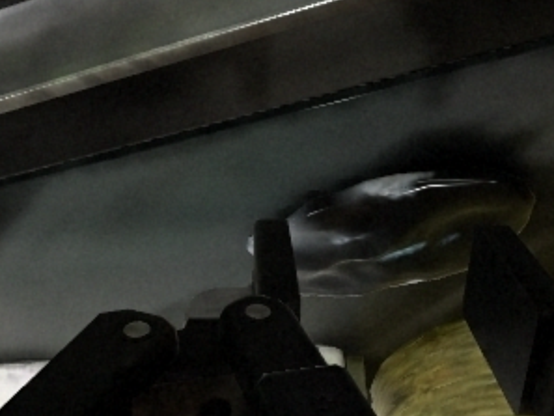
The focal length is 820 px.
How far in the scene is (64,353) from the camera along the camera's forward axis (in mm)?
111

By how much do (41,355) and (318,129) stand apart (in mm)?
188

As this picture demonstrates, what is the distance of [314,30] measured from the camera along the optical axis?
193 millimetres

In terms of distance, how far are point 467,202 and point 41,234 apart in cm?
13.3

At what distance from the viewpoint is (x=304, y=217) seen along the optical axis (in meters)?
0.242

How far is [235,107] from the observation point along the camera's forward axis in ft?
0.705

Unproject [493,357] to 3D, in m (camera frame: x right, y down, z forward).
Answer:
(0.040, 0.028, 0.157)

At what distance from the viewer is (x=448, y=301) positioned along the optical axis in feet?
1.010

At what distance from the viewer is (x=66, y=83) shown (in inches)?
8.05

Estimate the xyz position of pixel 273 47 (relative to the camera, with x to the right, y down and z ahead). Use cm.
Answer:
(-0.1, -3.8, 19.7)

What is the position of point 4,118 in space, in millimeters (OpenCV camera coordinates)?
(-73, -24, 215)

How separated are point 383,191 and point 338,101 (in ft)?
0.108

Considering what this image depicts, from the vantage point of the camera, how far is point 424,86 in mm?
208

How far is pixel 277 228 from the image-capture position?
0.161 meters

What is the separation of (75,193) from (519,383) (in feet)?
0.481

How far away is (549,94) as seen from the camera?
21.2 centimetres
